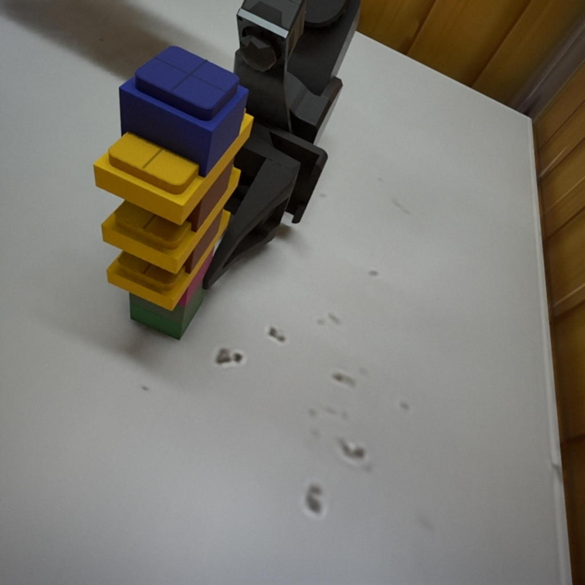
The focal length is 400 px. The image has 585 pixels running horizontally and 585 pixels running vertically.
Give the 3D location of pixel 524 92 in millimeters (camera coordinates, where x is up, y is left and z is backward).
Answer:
(304, -353, -611)

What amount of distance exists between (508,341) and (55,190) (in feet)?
1.16

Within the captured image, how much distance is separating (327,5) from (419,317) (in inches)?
8.66

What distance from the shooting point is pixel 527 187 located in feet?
1.54

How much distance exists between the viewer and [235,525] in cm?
19.4

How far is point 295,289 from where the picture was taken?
0.28m

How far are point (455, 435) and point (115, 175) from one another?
24.2 cm

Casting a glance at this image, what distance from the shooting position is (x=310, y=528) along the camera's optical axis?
0.20 metres

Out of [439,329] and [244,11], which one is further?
[439,329]

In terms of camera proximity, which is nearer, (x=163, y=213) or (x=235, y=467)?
(x=163, y=213)

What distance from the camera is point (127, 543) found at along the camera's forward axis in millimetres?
178

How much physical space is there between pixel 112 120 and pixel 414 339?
29.5cm

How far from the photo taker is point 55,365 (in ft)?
0.69

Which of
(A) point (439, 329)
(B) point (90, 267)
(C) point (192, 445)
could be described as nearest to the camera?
(C) point (192, 445)

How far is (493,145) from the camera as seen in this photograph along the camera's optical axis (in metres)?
0.51

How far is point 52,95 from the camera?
32.5 centimetres

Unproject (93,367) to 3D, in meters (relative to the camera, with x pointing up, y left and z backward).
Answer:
(-0.040, 0.107, -0.216)
